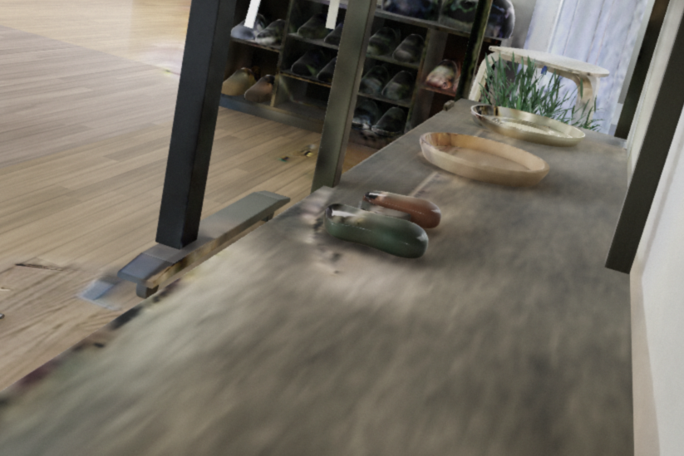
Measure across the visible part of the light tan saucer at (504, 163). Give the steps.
Physical size: about 16.7 cm
Edge pixels: (420, 144), (545, 175)
Apparent size = sqrt((545 - 420)^2 + (175 - 144)^2) = 129 px
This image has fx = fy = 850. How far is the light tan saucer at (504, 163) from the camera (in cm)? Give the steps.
Depth = focal length * physical size / apparent size = 850 * 16.7 / 129 = 110.0 cm
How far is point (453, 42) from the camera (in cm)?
318.3
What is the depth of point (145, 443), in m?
0.435
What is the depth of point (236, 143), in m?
2.714
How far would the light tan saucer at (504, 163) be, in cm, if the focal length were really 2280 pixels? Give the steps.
Depth = focal length * physical size / apparent size = 2280 * 16.7 / 129 = 295.2 cm
